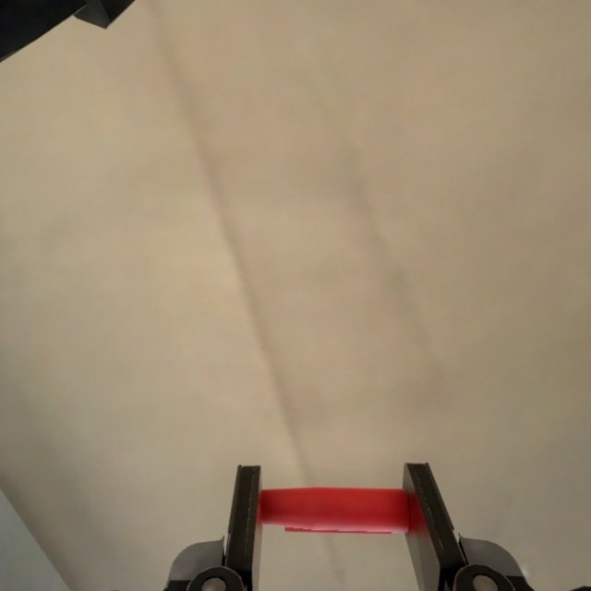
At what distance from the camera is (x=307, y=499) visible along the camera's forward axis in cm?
13.8

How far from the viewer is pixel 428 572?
0.379ft

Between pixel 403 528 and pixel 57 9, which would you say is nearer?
pixel 57 9

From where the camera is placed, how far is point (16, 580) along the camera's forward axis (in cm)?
16.3

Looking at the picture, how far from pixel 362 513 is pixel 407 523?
0.043ft

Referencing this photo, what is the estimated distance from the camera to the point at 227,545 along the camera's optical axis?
0.12 m

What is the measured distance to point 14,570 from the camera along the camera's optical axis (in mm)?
164

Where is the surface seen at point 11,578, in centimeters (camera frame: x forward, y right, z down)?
(16.2, -9.5, 9.5)

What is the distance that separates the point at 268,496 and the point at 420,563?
0.04 meters

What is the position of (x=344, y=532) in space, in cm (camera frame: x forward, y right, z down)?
(14.3, 1.5, 7.0)

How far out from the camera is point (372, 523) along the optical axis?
0.447ft

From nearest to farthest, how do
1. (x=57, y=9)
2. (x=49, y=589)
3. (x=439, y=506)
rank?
(x=57, y=9), (x=439, y=506), (x=49, y=589)

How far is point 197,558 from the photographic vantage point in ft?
0.37

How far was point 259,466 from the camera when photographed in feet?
0.46

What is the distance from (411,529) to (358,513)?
15mm

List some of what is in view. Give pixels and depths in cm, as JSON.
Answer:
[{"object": "red marker cap", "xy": [336, 512], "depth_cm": 13.6}]

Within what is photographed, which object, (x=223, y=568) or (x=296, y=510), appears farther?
(x=296, y=510)
